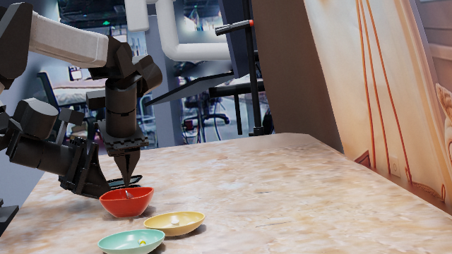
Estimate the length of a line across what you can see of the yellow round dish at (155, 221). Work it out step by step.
Physical size ≈ 9.3 cm
Edges: (144, 227), (204, 220)
Size in pixels = √((204 − 144)² + (227 − 220)²) = 60 px
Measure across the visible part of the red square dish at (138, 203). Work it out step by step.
Physical size ≈ 8.5 cm
Edges: (101, 204), (150, 200)
Size in pixels = √((150 − 101)² + (204 − 200)²) = 49 px
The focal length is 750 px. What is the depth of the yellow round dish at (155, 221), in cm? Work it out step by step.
Depth = focal length × physical size ÷ size in pixels = 750 × 9.3 ÷ 60 = 116.3 cm
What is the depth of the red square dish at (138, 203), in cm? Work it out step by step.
Depth = focal length × physical size ÷ size in pixels = 750 × 8.5 ÷ 49 = 130.1 cm
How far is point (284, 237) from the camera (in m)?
1.087
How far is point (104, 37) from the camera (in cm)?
129.2
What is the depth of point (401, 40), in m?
1.132
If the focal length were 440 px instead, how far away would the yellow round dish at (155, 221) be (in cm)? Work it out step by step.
Depth = focal length × physical size ÷ size in pixels = 440 × 9.3 ÷ 60 = 68.2 cm
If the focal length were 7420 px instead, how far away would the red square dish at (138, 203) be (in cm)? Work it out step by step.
Depth = focal length × physical size ÷ size in pixels = 7420 × 8.5 ÷ 49 = 1287.1 cm
